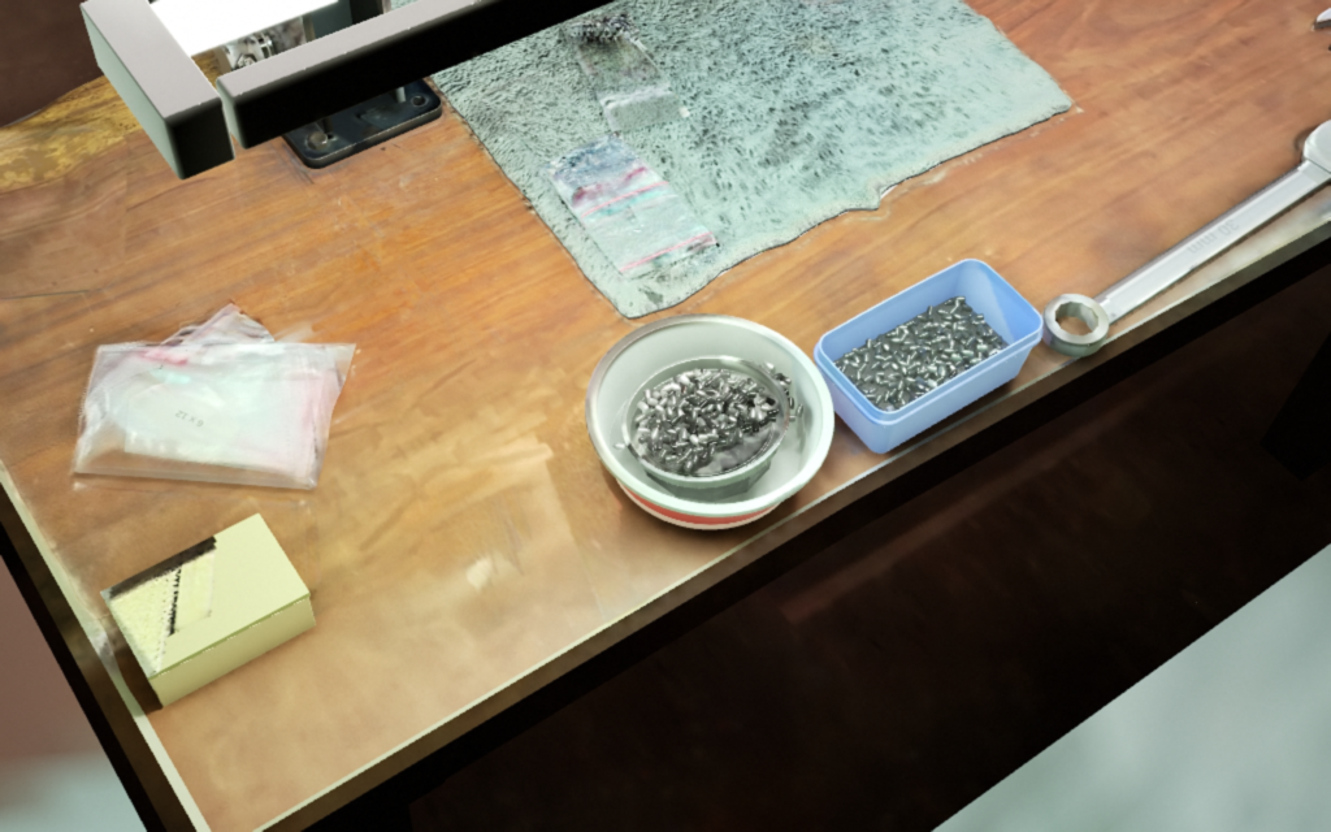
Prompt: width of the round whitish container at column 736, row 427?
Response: 10.1cm

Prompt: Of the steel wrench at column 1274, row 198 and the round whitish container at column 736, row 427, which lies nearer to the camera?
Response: the round whitish container

